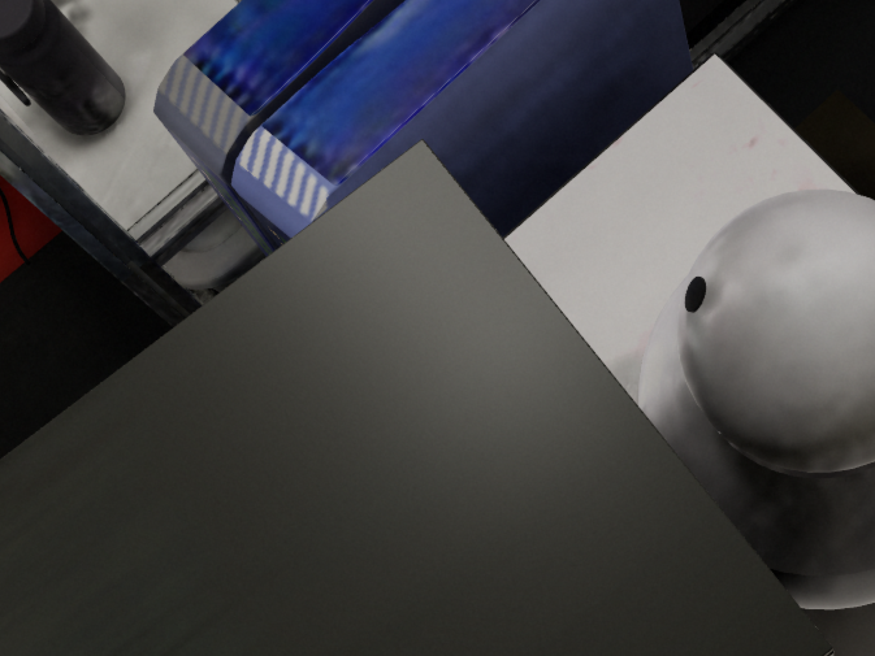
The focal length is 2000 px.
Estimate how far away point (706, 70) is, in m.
1.83
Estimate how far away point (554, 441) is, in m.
0.84
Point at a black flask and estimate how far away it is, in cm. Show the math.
Location: (87, 100)
Opposite edges: (9, 88), (72, 24)
Apparent span = √((72 - 9)² + (88 - 24)²) = 90 px
Actual span ≈ 8.5 cm
Distance from the camera = focal length × actual span / apparent span = 2000 × 8.5 / 90 = 188.9 cm
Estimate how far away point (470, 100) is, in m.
1.75
